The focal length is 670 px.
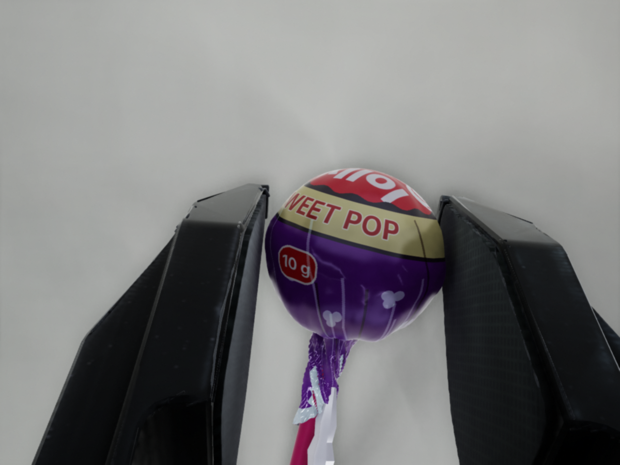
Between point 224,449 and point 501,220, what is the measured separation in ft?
0.15

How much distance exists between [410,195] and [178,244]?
35 mm

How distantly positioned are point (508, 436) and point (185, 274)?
3.6 cm

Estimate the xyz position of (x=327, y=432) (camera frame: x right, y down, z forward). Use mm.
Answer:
(3, 31, 104)

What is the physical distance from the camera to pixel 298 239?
88 mm

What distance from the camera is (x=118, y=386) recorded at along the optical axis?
0.209ft

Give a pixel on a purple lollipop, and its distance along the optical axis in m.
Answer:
[324, 253], 0.086 m

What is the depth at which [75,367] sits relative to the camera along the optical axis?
6.5 centimetres

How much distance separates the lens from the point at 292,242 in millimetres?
88

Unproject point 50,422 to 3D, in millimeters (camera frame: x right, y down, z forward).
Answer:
(-23, 17, 60)

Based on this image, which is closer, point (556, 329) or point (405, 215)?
point (556, 329)

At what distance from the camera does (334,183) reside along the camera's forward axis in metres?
0.09

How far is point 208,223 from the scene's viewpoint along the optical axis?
0.07 metres

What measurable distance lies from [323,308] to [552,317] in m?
0.03

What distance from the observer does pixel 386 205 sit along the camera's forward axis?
3.46 inches

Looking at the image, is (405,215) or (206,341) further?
(405,215)

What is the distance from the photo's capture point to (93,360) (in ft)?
0.22
